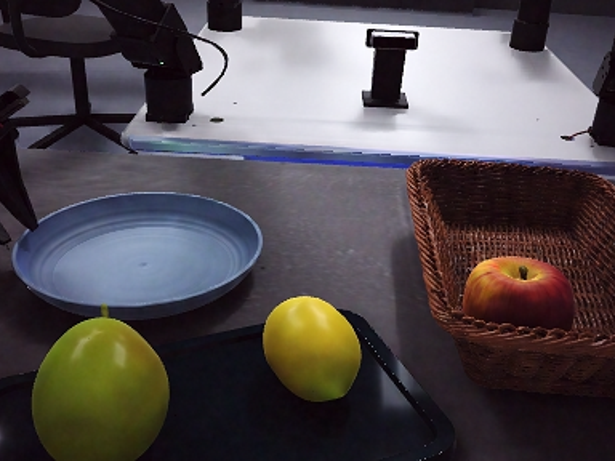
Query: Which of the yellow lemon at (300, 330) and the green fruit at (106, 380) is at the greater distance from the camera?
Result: yellow lemon
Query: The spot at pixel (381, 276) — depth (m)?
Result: 0.597
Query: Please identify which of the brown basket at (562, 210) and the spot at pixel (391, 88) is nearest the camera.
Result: brown basket at (562, 210)
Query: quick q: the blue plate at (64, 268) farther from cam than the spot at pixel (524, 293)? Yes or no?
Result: yes
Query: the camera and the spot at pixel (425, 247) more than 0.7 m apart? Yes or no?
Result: no
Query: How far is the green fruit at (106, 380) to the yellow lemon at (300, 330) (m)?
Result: 0.118
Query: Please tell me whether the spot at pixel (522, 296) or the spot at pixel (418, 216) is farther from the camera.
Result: spot at pixel (418, 216)
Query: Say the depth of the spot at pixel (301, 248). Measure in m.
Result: 0.635
